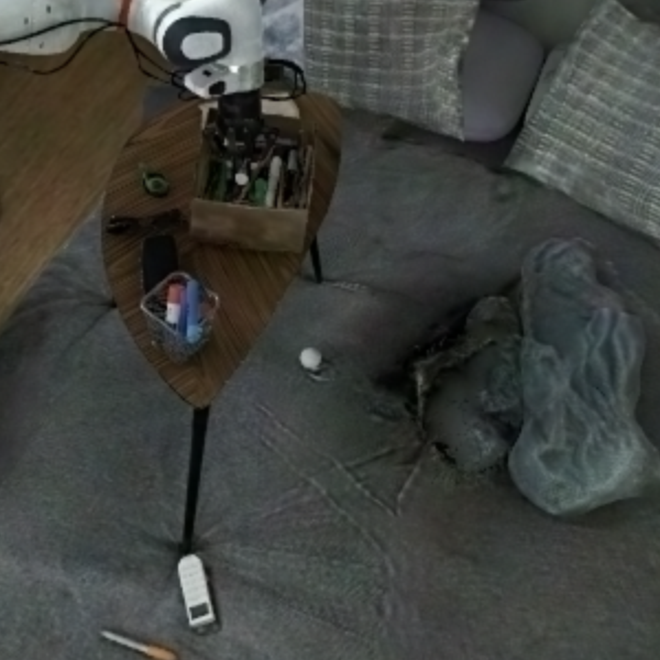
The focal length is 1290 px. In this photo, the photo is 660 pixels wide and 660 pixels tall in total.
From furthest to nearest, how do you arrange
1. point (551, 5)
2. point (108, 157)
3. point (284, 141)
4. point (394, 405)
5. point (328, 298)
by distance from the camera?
point (108, 157) > point (551, 5) > point (328, 298) > point (394, 405) > point (284, 141)

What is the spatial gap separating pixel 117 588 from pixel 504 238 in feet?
3.802

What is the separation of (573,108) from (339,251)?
612mm

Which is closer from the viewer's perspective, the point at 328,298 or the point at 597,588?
the point at 597,588

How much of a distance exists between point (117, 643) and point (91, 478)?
1.105 feet

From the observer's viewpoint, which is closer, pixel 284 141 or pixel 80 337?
pixel 284 141

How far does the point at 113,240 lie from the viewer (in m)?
2.209

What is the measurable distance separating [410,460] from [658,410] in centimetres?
53.4

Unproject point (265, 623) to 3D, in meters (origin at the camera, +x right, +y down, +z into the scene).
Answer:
(-0.115, 0.521, 2.304)

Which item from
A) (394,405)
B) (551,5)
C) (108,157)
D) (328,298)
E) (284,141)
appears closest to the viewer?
(284,141)

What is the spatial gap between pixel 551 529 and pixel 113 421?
0.871m

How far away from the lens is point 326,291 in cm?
282.2

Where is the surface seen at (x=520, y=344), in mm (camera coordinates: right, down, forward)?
(395, 29, 2672)

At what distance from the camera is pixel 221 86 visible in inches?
82.17

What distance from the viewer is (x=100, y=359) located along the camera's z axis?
8.636 feet

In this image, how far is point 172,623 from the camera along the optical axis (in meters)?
2.303

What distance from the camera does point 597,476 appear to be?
243.2cm

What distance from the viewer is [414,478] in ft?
8.160

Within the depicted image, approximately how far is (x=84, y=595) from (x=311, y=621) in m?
0.408

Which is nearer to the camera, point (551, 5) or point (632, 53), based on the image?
point (632, 53)

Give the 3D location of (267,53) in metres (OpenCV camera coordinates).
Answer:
(-0.152, -0.670, 3.102)

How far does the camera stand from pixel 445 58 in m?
2.767

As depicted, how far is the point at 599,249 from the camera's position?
287.9cm
